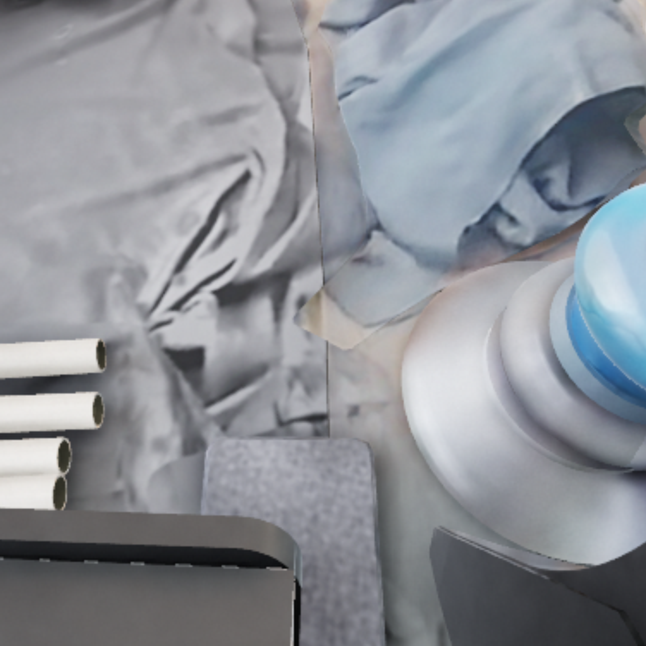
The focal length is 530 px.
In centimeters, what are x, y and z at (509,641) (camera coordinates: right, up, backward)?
(3.5, -6.1, -10.1)

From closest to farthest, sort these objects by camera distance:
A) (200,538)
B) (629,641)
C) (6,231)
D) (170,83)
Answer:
(200,538) < (629,641) < (6,231) < (170,83)

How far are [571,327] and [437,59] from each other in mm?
148

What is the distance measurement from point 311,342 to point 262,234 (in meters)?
0.059

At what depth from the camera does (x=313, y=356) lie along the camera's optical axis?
0.699ft

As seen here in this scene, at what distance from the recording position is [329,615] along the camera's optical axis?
0.528 ft

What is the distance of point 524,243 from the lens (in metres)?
0.246

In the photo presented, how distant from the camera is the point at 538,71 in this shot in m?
0.240

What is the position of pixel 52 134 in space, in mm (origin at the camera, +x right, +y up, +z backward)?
(-135, 93, -267)

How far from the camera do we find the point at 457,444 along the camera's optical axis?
0.615ft

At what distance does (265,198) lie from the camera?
0.833ft

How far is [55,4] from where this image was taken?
0.321m

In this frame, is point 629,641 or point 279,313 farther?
point 279,313

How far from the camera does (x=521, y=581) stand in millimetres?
96

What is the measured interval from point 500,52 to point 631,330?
165 millimetres

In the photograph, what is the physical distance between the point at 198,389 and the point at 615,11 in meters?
0.262

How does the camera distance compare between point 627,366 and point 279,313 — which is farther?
point 279,313
